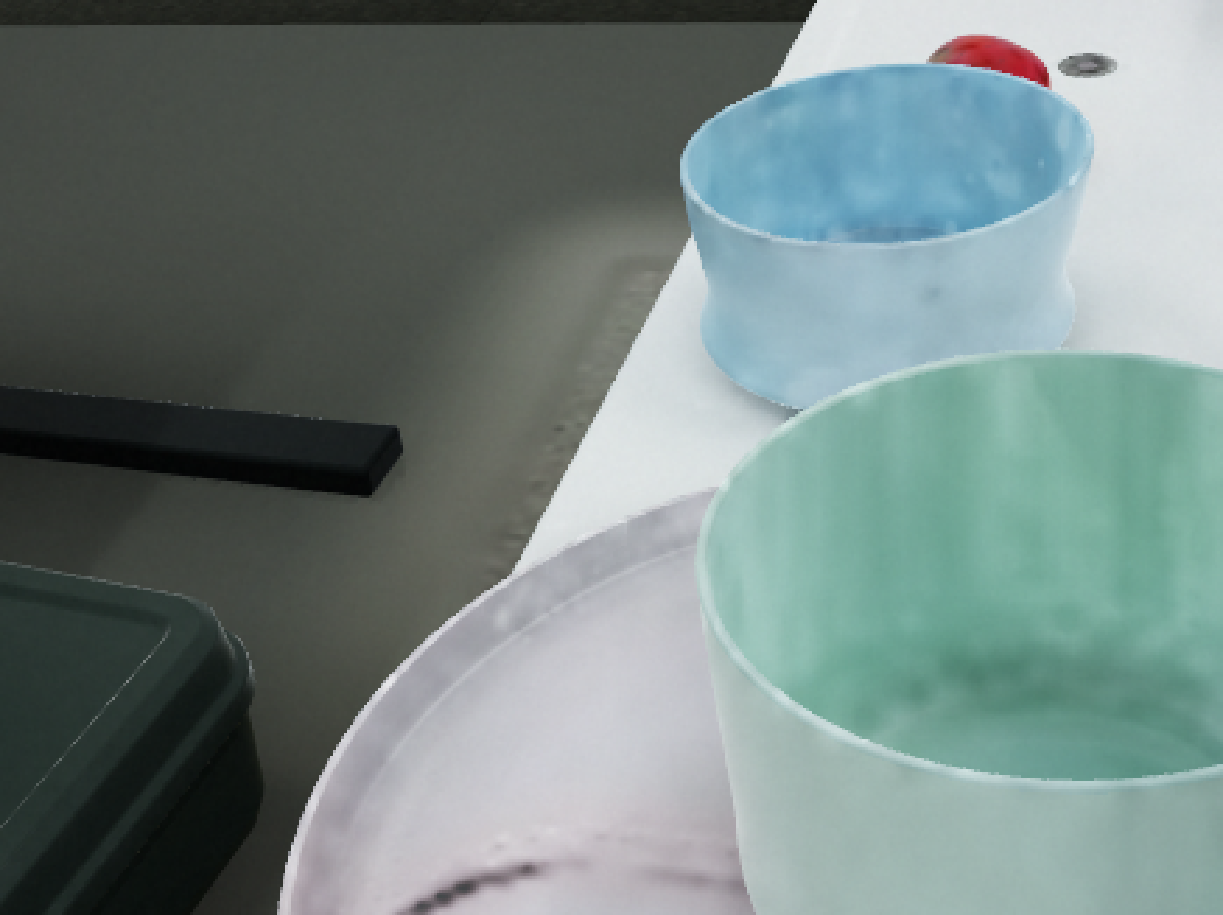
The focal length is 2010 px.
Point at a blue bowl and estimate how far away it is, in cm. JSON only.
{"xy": [936, 166], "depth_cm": 60.9}
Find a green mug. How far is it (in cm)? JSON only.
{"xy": [1204, 726], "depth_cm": 42.2}
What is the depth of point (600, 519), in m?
0.530
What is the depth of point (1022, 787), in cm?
30.3
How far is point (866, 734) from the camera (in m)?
0.434
